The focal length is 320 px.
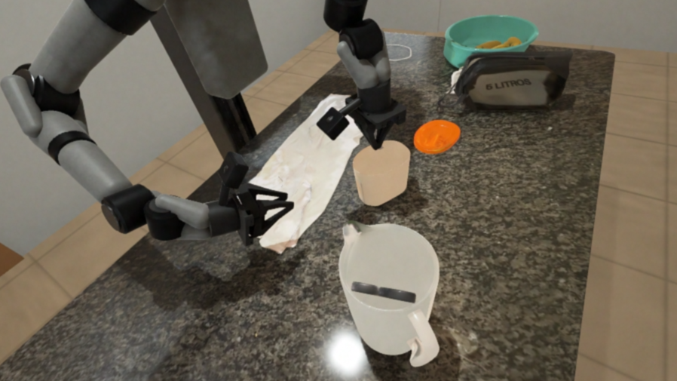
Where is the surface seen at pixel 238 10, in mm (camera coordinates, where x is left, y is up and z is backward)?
(226, 406, -727)

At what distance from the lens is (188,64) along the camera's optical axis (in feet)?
2.695

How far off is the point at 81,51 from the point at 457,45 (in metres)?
0.907

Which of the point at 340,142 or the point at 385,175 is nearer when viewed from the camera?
the point at 385,175

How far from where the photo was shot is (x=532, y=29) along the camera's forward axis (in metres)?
0.966

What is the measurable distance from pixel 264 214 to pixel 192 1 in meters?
0.459

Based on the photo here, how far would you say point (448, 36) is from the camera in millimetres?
996

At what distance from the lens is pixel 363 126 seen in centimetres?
56.6

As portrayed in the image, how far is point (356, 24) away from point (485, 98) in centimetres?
49.4

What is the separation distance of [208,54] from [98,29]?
222mm

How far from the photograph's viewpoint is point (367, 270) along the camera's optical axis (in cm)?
50.3

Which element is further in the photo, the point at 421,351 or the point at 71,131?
the point at 71,131

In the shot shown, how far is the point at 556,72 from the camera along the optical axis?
2.472 feet

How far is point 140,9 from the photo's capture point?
1.658 ft

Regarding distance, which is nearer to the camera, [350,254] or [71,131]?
[350,254]

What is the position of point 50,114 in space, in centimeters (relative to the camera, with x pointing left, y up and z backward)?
(48.3, 12.7, -53.3)

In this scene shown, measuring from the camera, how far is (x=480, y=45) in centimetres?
103.9

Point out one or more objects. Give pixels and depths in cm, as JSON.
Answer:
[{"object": "bag", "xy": [514, 84], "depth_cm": 78.9}, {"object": "orange lid", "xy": [440, 134], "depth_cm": 81.1}, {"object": "beige container", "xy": [384, 173], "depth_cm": 61.6}]
